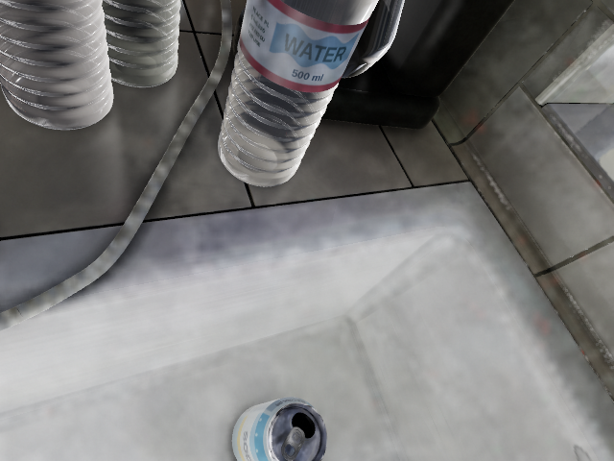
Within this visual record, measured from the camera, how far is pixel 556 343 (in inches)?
11.84

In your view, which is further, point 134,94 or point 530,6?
point 530,6

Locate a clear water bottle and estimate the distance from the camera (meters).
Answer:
(275, 118), 0.225 meters

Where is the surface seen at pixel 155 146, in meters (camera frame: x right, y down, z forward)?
(-0.110, -0.061, 0.274)

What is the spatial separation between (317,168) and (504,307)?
19.3 centimetres

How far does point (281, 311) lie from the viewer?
1.268ft

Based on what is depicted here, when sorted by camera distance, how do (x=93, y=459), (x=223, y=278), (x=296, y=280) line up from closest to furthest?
(x=223, y=278)
(x=296, y=280)
(x=93, y=459)

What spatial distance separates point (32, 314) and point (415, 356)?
353mm

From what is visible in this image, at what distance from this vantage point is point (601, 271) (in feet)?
0.984

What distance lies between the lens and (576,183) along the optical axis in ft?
1.006

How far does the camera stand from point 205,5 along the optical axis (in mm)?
380

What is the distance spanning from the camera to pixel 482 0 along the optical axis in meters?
0.288

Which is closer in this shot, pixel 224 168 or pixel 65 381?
pixel 224 168

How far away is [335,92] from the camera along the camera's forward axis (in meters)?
0.326

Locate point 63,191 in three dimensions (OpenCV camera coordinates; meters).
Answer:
(-0.151, -0.024, 0.234)

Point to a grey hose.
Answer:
(56,294)

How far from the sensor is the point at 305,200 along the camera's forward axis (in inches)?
11.61

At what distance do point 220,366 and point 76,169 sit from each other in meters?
0.281

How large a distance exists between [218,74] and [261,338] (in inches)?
11.76
